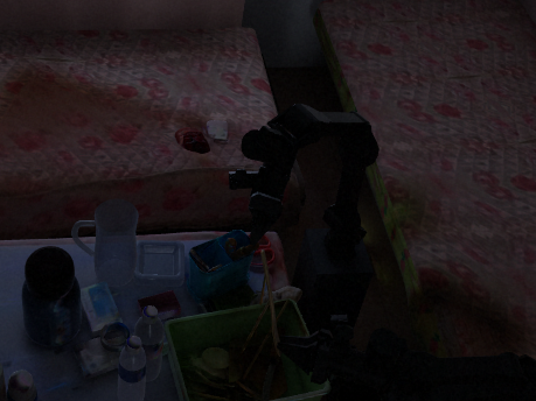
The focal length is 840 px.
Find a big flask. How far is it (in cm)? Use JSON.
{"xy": [46, 292], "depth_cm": 176.7}
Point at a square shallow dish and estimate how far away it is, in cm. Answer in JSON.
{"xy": [161, 271], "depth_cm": 205.9}
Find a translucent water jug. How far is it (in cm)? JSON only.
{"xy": [124, 219], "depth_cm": 199.4}
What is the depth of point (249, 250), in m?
1.948
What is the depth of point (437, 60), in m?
2.838
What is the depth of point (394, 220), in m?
2.373
